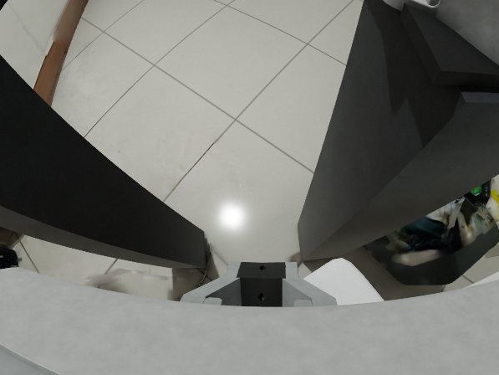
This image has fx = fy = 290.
the spot at pixel 88,190 approach depth from fingertips (centimetres)	24
side offset from the jaws to the spot at pixel 88,190 (centimetres)	left by 28
tip-to-spot at pixel 345,80 offset (centimetres)	right by 8, up by 12 and forward by 19
